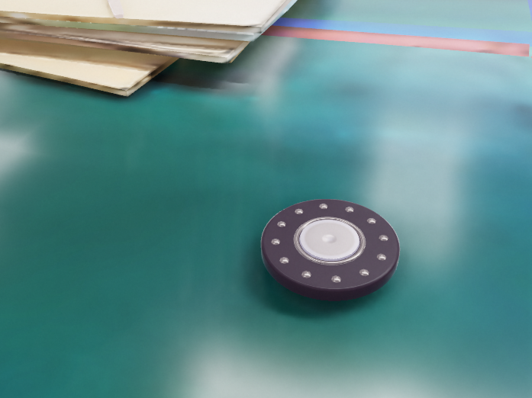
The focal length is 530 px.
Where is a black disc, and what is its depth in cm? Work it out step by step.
Location: (357, 254)
Opposite edges: (261, 250), (399, 250)
Span in pixels = 399 − 261 = 138 px
Physical span ≈ 4.1 cm
Depth = focal length × physical span / span in pixels = 530 × 4.1 / 138 = 15.7 cm
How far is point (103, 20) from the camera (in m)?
0.281
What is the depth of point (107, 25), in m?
0.281
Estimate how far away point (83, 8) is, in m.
0.293
